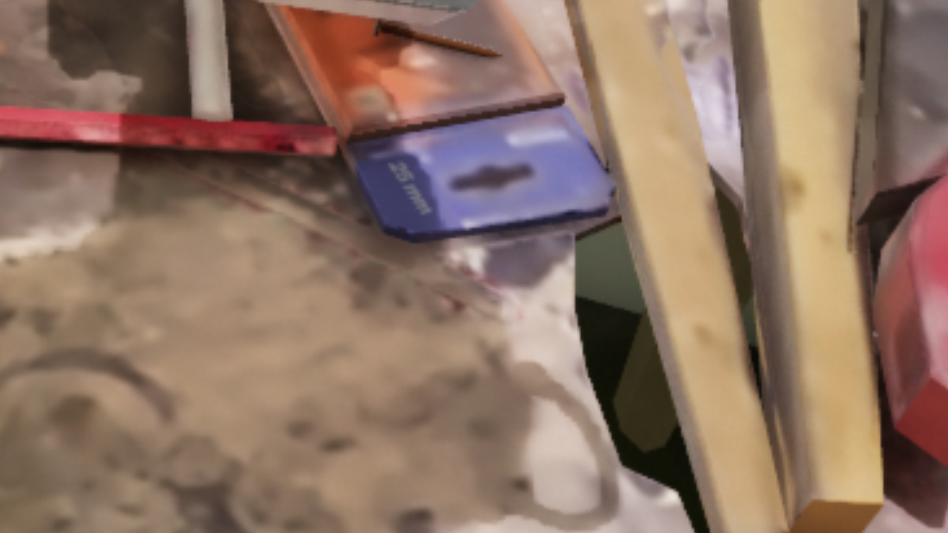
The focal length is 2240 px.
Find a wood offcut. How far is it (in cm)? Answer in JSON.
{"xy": [659, 146], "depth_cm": 60.5}
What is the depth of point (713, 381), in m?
0.55
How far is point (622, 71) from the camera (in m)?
0.62
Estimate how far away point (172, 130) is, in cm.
57.3
